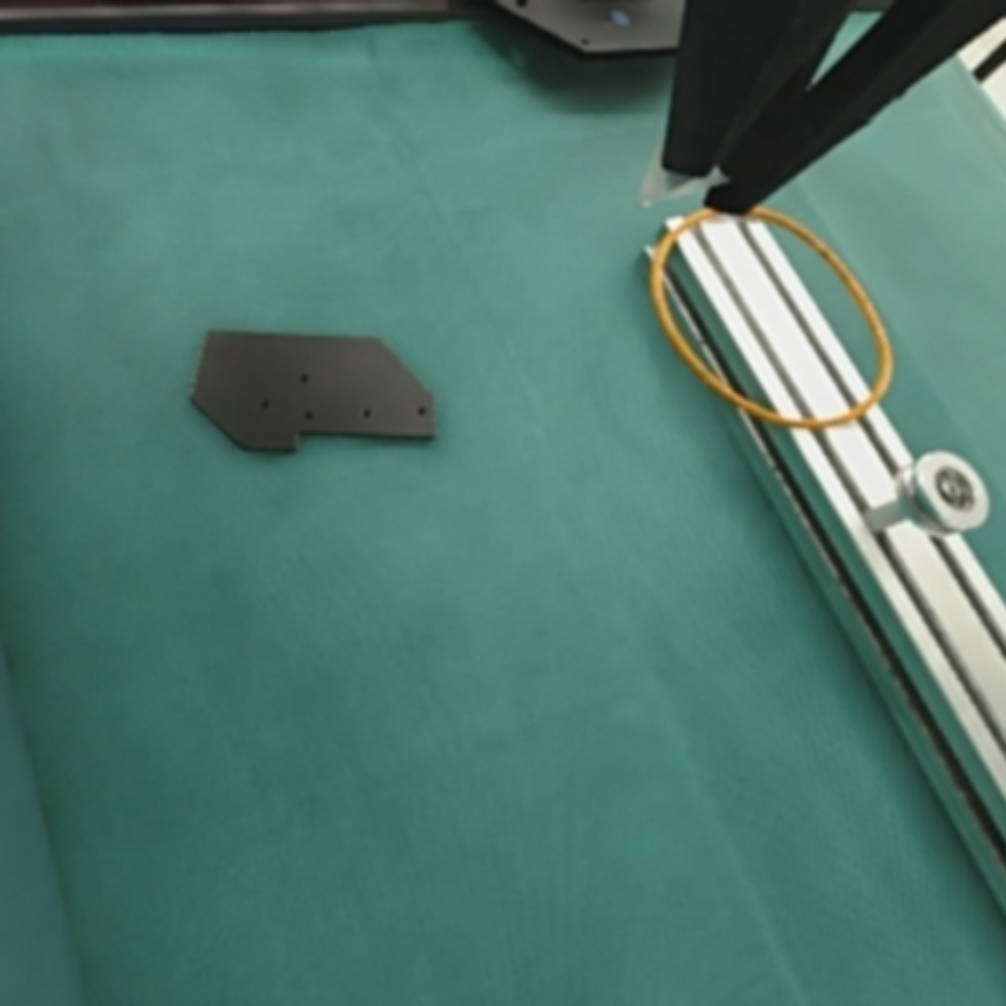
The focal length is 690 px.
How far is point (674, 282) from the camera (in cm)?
35.4
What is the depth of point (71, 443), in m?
0.255
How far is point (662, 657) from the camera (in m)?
0.287
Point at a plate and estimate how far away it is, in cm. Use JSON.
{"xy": [359, 385], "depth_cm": 29.2}
